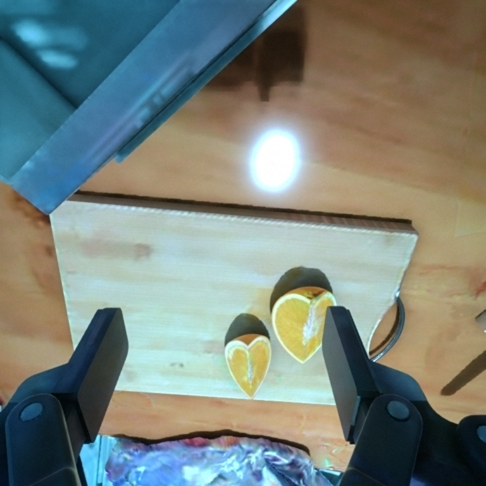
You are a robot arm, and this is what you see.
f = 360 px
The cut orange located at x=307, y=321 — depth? Approximately 32 cm.
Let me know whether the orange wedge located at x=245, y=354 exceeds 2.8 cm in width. Yes.
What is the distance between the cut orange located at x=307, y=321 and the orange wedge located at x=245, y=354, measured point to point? Approximately 7 cm.
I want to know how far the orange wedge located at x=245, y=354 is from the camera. Approximately 35 cm.
